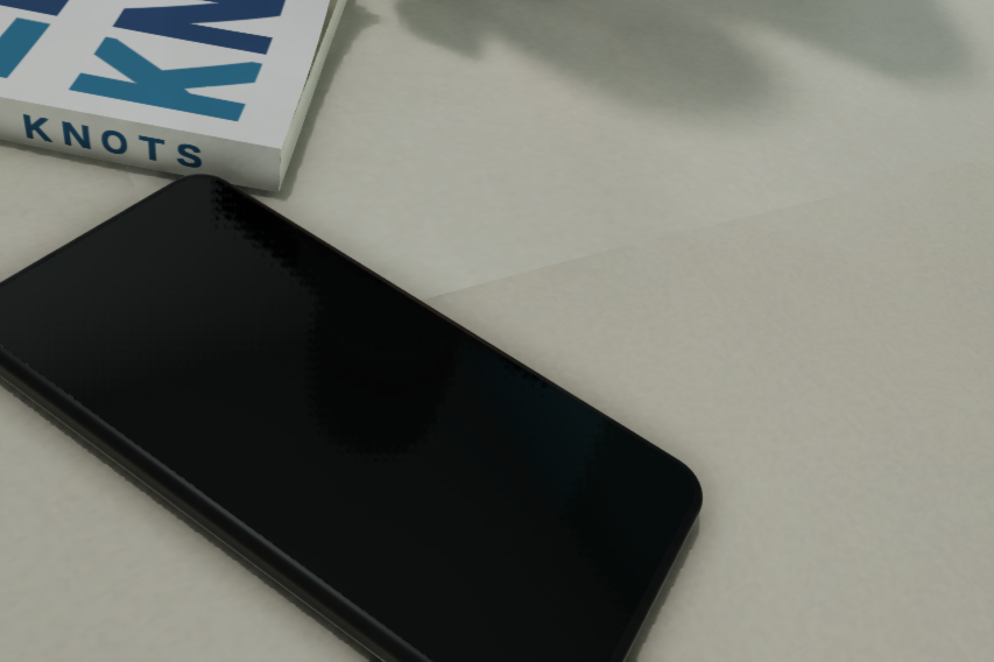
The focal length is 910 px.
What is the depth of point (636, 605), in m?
0.175
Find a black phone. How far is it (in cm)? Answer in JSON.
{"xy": [301, 405], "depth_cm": 19.0}
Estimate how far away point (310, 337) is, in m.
0.204
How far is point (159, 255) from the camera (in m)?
0.211
